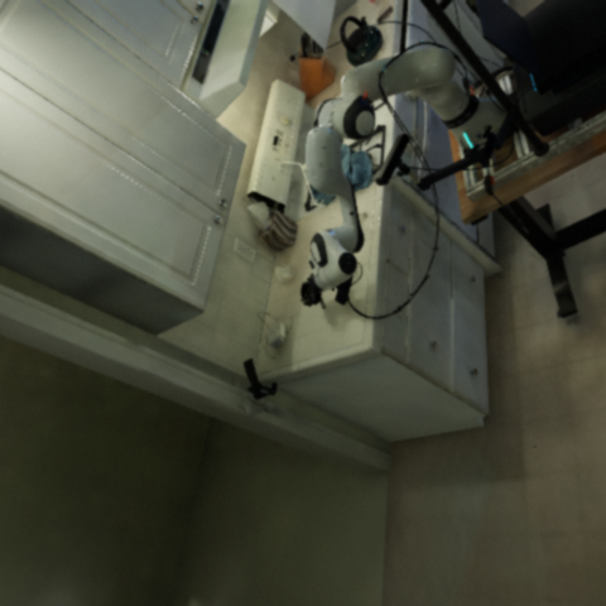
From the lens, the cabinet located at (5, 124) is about 150 centimetres away.
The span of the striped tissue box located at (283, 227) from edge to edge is 15 centimetres.
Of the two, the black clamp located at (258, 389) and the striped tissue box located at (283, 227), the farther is the striped tissue box.
